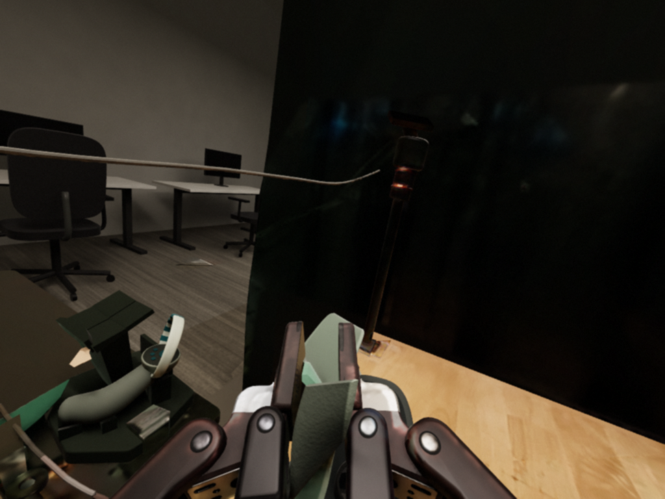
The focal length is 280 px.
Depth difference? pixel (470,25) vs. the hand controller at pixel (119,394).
approximately 0.161 m
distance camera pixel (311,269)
approximately 0.741 m
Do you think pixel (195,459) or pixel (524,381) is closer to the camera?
pixel (195,459)
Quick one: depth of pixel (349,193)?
approximately 0.696 m
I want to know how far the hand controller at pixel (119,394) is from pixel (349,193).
approximately 0.561 m
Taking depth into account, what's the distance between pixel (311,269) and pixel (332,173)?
approximately 0.250 m
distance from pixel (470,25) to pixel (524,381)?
approximately 0.715 m
